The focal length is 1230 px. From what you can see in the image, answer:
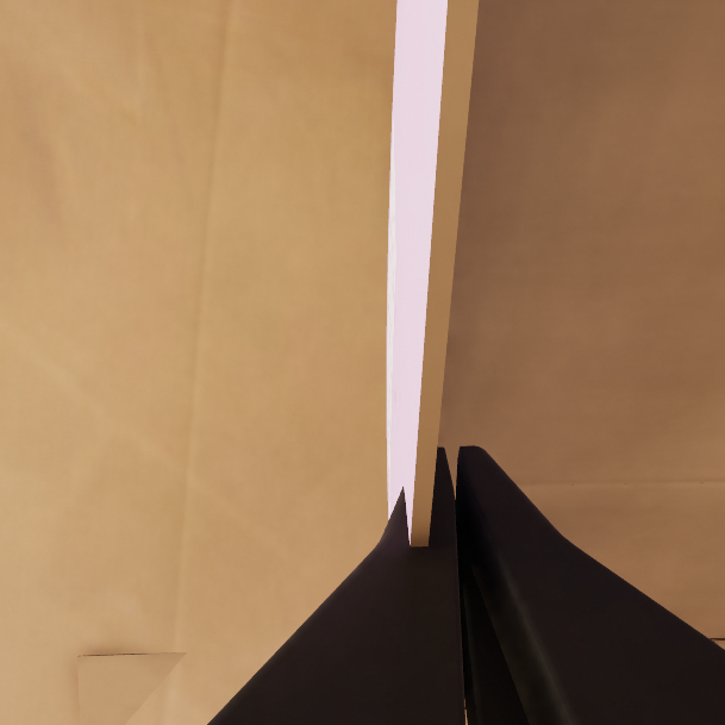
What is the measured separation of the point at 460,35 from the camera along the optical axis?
7.3 cm

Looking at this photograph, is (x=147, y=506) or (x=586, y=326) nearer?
(x=586, y=326)

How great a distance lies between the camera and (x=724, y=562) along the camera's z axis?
1.107ft

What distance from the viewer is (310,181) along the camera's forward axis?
39.1cm

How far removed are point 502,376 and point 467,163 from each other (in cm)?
6.4

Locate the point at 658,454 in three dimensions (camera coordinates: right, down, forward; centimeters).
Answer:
(7.0, 2.2, 29.1)

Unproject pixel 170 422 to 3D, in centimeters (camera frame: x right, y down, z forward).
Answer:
(-6.0, 1.9, 38.6)

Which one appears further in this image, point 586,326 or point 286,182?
point 286,182

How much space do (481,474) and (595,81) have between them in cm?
8.7

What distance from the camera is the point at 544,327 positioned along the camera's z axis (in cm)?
25.4

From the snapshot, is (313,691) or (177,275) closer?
(313,691)

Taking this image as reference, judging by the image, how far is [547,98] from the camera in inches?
8.09

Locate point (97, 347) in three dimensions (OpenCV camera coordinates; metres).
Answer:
(-0.084, -0.005, 0.387)

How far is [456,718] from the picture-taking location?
0.289ft

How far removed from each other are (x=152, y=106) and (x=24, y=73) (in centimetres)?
4.2

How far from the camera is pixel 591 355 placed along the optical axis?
26.2cm

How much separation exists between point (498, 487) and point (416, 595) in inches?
1.25

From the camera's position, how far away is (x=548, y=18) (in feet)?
0.63

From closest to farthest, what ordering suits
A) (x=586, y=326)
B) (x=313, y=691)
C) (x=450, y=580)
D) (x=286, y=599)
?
(x=313, y=691)
(x=450, y=580)
(x=586, y=326)
(x=286, y=599)

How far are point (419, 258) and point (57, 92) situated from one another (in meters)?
0.32

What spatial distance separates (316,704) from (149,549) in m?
0.30

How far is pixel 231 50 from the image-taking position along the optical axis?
0.39 meters

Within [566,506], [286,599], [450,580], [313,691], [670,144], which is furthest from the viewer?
[286,599]
